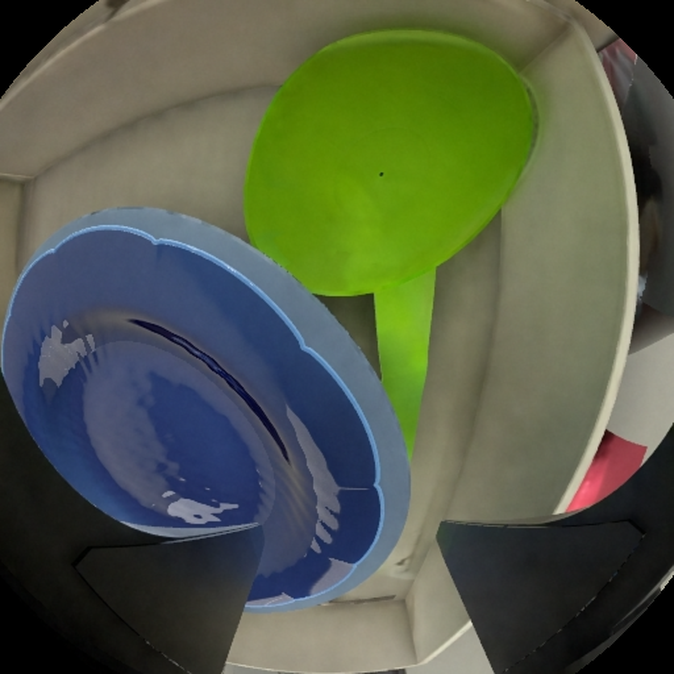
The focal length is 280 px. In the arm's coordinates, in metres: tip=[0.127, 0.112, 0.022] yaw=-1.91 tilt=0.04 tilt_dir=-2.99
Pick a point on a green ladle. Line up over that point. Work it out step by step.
Green ladle: pixel (374, 112)
Where the gripper would land: (350, 518)
Gap right in the image ≈ 0.010 m
Gap up in the image ≈ 0.171 m
Image right, in the arm's axes = (cos(yaw), sin(yaw)) = (cos(-1.91), sin(-1.91)) = (-0.333, -0.943)
Image up, in the arm's axes = (-sin(yaw), cos(yaw)) = (0.943, -0.333)
Move = gap right · image right + gap up · image up = 0.010 · (-0.333, -0.943) + 0.171 · (0.943, -0.333) = (0.158, -0.066) m
Goal = tip + move = (0.127, 0.112) + (0.158, -0.066) = (0.285, 0.046) m
Length of the move = √(0.158² + (-0.066)²) = 0.171 m
Lined up to begin with (within 0.02 m)? 0.171 ≥ 0.02, so no
